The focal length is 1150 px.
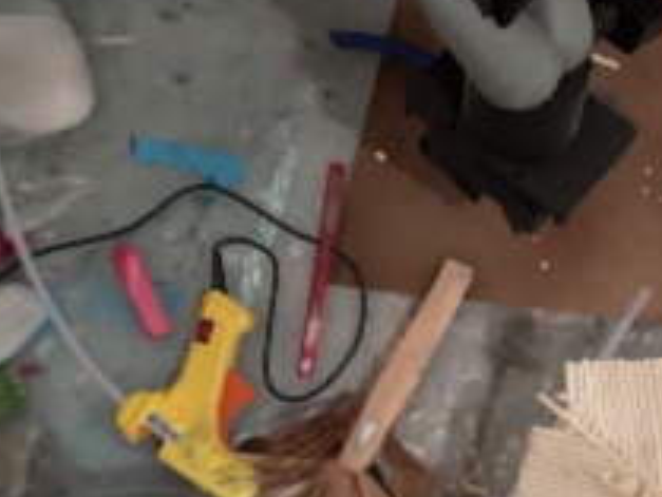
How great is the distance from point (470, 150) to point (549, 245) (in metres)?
0.20

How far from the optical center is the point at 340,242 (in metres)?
0.76

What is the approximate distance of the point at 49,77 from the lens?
0.78 metres

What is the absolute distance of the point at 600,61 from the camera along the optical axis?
743 mm

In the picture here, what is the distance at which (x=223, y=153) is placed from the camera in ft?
2.56

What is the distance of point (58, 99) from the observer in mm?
787

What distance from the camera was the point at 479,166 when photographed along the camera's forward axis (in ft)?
1.83

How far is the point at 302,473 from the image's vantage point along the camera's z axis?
2.382ft

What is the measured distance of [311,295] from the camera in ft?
2.46

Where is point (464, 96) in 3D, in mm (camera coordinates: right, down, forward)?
(65, -75, 568)

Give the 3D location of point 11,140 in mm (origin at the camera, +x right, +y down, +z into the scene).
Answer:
(-200, -68, 798)

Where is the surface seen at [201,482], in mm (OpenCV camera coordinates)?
(-78, 145, 730)

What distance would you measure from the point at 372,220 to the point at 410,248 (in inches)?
1.22

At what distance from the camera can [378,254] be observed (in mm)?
753

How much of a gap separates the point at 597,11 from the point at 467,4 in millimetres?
126
